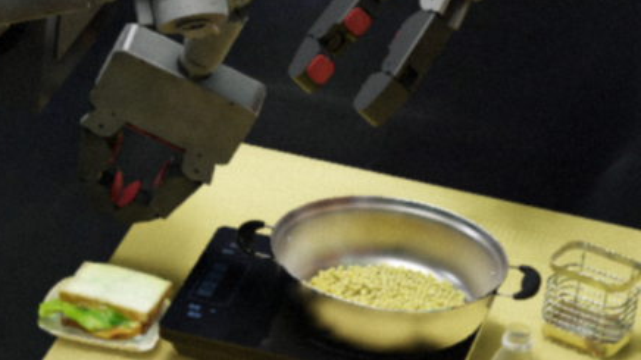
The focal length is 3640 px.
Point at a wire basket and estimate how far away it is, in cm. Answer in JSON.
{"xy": [578, 316], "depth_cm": 430.6}
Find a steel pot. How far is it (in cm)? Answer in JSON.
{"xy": [365, 224], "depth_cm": 427.5}
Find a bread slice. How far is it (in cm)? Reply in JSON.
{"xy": [80, 290], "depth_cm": 419.2}
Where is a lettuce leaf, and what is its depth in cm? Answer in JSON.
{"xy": [96, 316], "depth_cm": 416.9}
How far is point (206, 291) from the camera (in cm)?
420.1
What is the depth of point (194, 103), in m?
4.087
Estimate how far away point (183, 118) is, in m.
4.112
